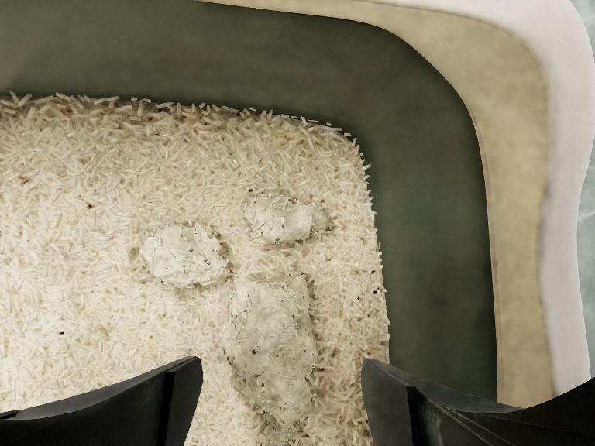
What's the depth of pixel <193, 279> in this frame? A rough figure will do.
15 centimetres

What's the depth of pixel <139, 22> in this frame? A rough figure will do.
11 centimetres

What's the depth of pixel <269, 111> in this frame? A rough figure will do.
16 centimetres

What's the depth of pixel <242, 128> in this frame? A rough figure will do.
16 centimetres

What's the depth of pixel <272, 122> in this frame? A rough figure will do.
16 centimetres

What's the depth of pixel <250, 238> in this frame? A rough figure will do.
16 centimetres

